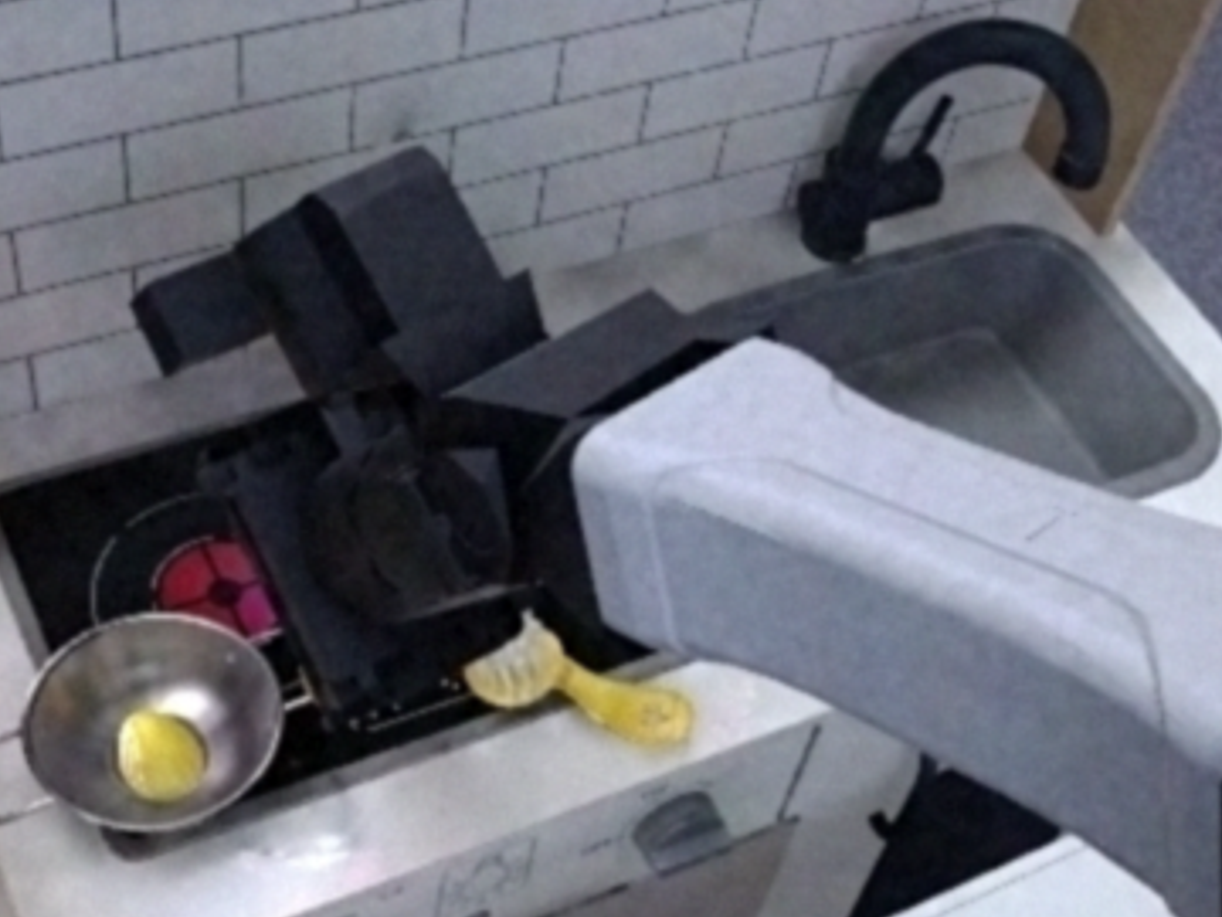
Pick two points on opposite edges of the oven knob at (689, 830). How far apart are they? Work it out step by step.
Physical size ≈ 3.8 cm
Opposite edges: (641, 854), (720, 815)
Apparent size = √((720 − 641)² + (854 − 815)²) = 88 px
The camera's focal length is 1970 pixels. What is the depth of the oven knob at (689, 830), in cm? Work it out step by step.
Depth = focal length × physical size ÷ apparent size = 1970 × 3.8 ÷ 88 = 85.1 cm
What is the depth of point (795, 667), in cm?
42.6
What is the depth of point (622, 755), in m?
0.80
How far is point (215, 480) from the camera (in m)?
0.62
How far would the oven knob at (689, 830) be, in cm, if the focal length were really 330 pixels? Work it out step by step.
Depth = focal length × physical size ÷ apparent size = 330 × 3.8 ÷ 88 = 14.2 cm
